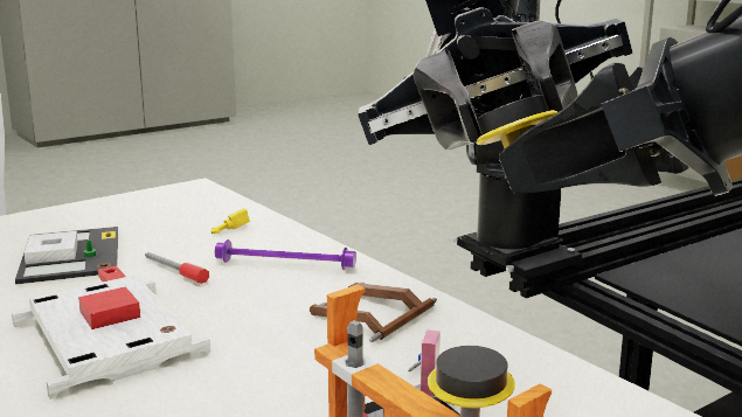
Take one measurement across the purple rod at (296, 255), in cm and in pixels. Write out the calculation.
Real size ≈ 17.1 cm
Edge pixels: (214, 250), (356, 259)
Apparent size = √((356 - 214)² + (259 - 250)²) = 142 px
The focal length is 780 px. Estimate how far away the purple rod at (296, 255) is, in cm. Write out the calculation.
Distance = focal length · real size / apparent size = 780 · 17.1 / 142 = 93.9 cm
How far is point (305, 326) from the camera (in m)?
0.791
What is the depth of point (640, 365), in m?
1.035
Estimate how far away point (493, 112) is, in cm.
38.2
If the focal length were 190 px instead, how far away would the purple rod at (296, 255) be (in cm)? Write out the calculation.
Distance = focal length · real size / apparent size = 190 · 17.1 / 142 = 22.9 cm
